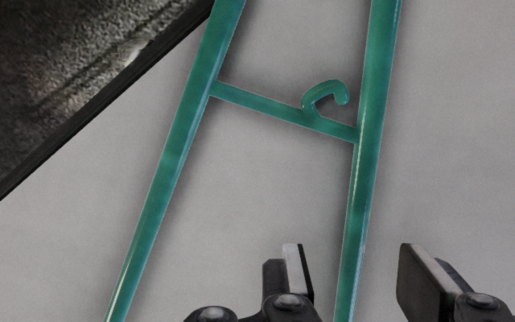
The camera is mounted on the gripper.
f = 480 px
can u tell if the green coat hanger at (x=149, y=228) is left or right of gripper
left

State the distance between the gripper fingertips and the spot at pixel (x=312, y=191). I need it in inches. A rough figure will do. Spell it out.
one inch

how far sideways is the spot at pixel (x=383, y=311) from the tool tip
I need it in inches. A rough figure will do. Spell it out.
right by one inch

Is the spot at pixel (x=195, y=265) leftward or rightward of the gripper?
left

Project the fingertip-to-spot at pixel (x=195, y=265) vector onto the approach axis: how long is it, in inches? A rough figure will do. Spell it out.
one inch

